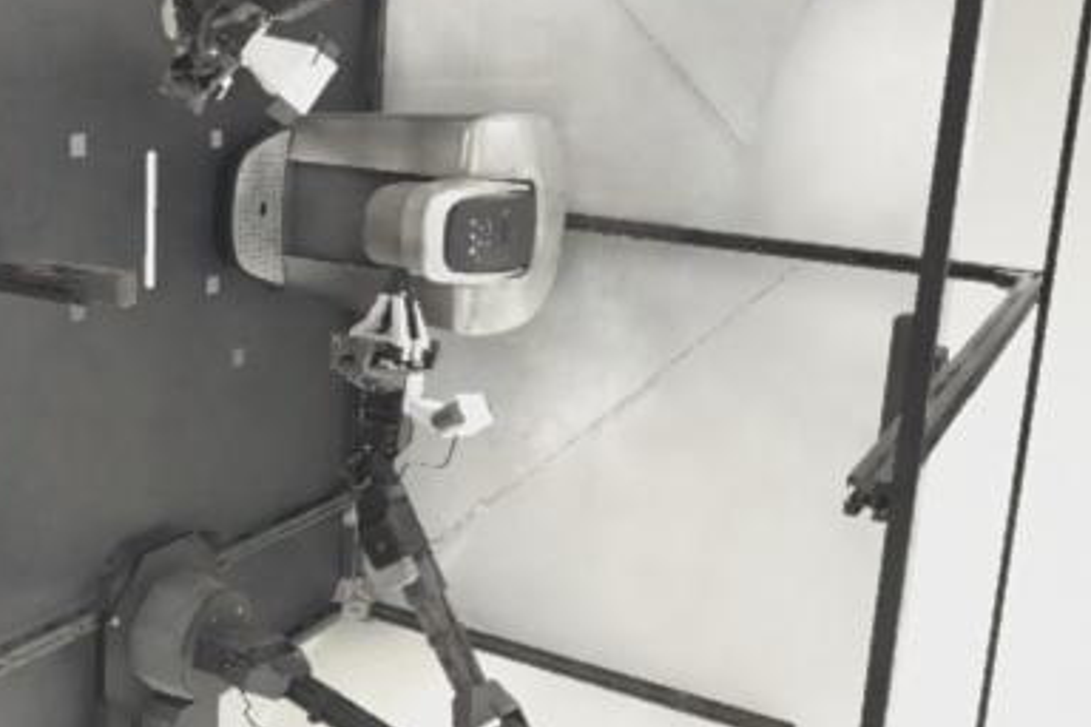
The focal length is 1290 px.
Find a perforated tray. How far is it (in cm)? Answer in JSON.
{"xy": [265, 251], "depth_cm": 152.6}
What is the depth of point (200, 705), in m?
1.454
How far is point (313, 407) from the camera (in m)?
1.726
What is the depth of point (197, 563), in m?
1.486
